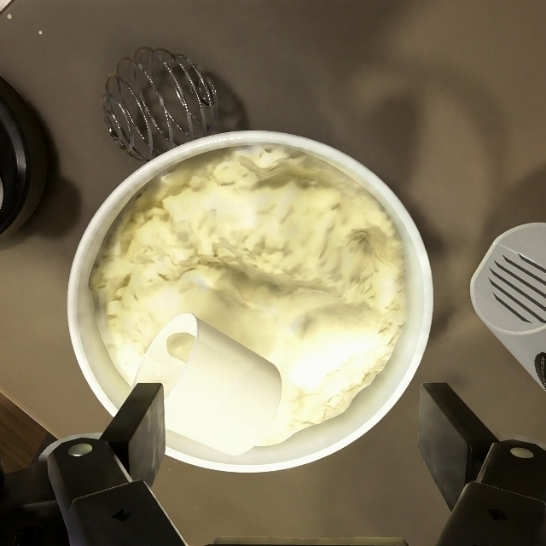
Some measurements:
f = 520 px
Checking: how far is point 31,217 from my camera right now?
I'd say 279 mm.
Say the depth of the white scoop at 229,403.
Roughly 204 mm.
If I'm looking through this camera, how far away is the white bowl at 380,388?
259 mm.
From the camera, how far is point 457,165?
I'd estimate 287 mm.
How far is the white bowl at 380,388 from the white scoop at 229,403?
That's roughly 90 mm.
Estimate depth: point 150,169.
Maybe 208 mm.
